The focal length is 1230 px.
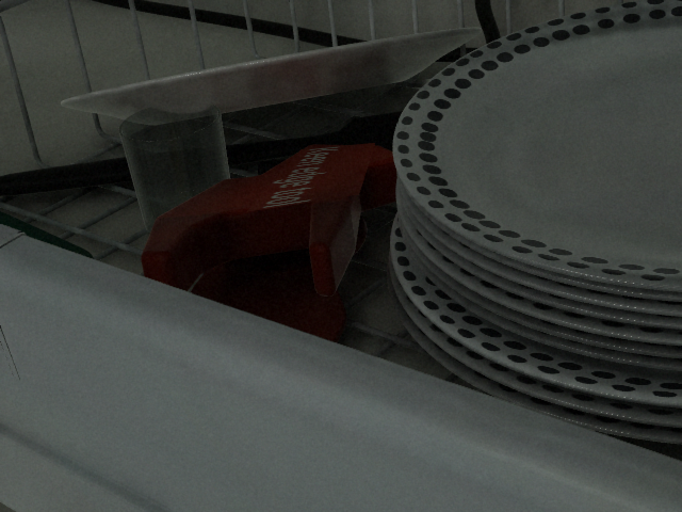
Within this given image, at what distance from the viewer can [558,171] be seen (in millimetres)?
492

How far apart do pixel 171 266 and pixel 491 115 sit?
0.160 m

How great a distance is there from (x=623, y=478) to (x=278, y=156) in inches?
18.72

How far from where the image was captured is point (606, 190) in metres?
0.473

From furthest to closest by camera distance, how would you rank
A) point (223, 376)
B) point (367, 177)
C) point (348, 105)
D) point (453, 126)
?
point (348, 105) → point (367, 177) → point (453, 126) → point (223, 376)

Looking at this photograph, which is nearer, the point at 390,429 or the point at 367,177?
the point at 390,429

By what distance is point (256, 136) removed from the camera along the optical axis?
0.720 meters

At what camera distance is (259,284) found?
54.3 cm

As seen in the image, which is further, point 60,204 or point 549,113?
point 60,204

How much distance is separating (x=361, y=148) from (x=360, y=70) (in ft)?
0.144

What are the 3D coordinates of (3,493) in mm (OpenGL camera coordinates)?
(-105, -74, -382)

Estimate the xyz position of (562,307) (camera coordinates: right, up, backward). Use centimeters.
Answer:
(7.4, -1.7, -40.8)

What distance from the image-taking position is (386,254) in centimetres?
57.4

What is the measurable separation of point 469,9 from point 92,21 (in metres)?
0.341

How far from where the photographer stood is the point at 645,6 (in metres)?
0.590

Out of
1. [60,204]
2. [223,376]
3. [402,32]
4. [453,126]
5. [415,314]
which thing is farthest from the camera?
[402,32]

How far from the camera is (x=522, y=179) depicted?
0.488 metres

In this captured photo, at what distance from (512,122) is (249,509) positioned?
0.288m

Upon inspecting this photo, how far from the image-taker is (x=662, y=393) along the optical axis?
0.394 metres

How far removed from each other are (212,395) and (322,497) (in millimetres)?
33

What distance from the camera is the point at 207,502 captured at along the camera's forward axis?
0.979 feet

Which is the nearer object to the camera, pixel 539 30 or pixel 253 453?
pixel 253 453

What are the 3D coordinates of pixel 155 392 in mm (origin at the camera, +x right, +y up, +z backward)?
(-44, -32, -288)
